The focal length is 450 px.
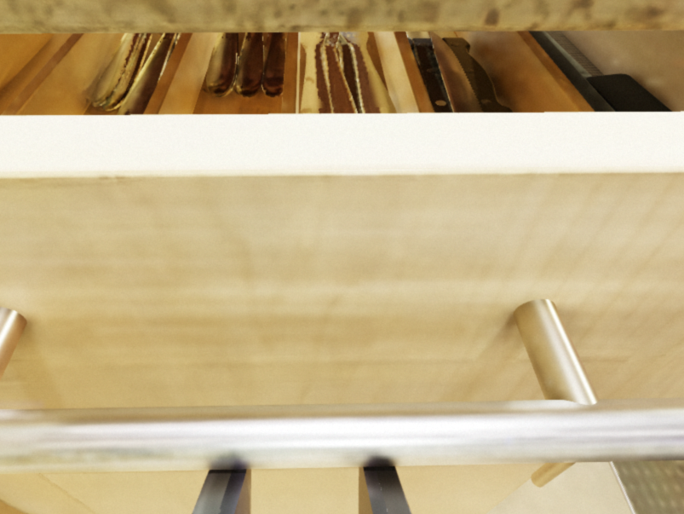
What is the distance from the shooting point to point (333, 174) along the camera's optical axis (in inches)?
3.02

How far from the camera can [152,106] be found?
187 millimetres

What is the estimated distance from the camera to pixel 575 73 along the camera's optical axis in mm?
301

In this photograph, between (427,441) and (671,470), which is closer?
(427,441)

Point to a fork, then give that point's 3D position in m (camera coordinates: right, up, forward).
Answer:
(246,87), at (-0.057, 0.100, 0.256)

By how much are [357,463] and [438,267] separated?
0.139 feet

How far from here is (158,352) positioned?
116 millimetres

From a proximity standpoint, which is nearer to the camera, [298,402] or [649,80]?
[298,402]

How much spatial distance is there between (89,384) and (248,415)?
0.233ft

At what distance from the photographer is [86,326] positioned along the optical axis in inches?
4.15

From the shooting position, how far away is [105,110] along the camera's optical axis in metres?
0.238

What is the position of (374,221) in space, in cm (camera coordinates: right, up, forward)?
(0.6, 0.7, 8.6)

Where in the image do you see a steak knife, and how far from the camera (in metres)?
(445, 64), 0.286 metres

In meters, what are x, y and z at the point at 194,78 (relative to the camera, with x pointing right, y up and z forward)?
(-0.084, 0.101, 0.244)

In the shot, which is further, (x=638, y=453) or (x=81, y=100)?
(x=81, y=100)

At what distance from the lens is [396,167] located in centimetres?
7.8

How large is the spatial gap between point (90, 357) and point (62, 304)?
0.024 meters

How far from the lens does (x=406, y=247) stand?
3.63 inches

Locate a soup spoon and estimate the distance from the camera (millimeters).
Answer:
(104, 92), 241 millimeters

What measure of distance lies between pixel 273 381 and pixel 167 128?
81 mm
